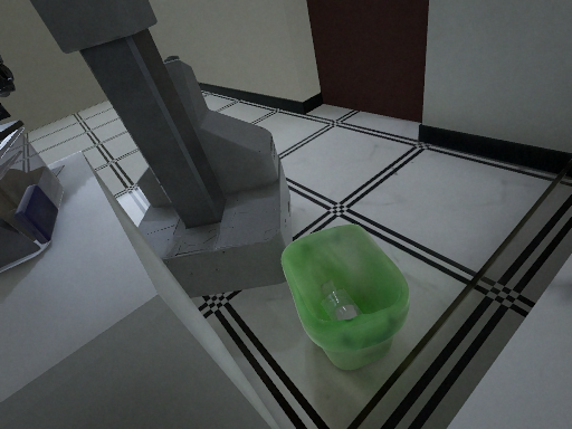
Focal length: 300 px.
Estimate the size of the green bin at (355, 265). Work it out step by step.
Real size: about 34.9 cm
Opposite edges: (323, 229), (378, 359)
Size in the image = sqrt((378 - 323)^2 + (359 - 229)^2) = 141 px
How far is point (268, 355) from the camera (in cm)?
83.9
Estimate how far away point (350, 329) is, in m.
0.58
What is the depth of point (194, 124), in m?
0.95
